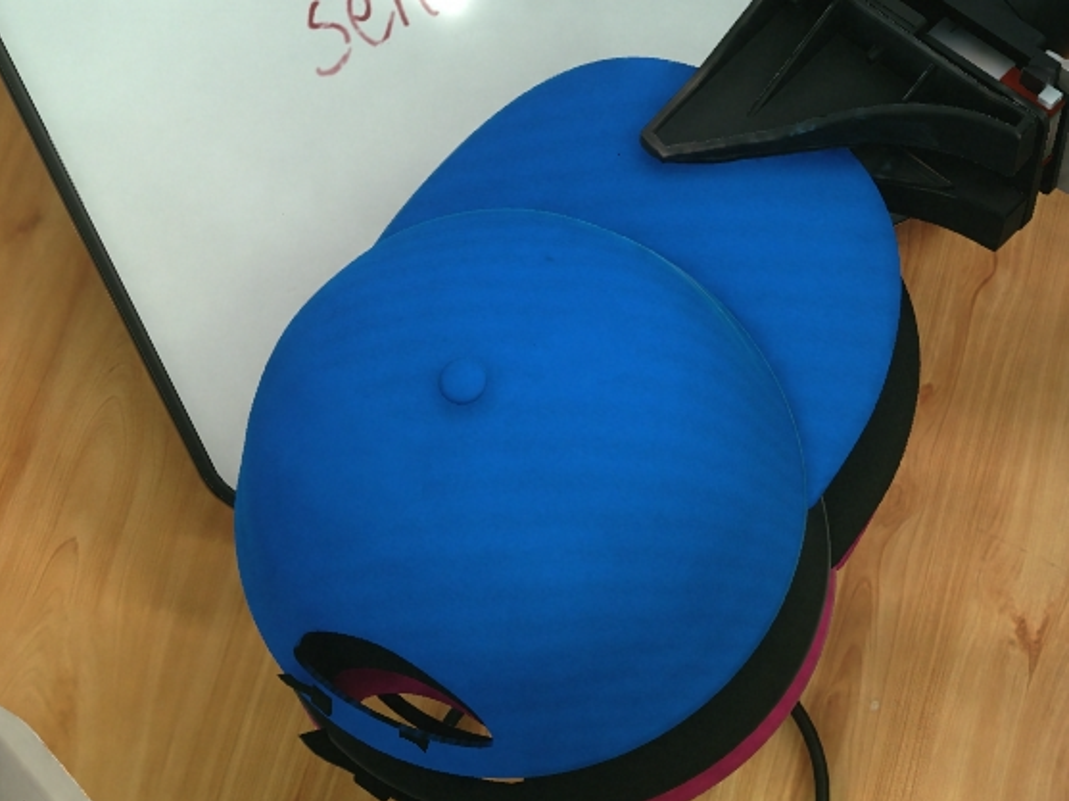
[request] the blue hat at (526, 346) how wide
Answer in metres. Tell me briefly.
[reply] Side to side, the width of the blue hat at (526, 346) is about 0.17m.
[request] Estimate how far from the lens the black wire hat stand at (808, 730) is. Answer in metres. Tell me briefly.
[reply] The camera is separated from the black wire hat stand at (808, 730) by 1.89m.
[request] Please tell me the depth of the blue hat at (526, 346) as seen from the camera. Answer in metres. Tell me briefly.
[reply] The blue hat at (526, 346) appears at a camera distance of 1.61m.
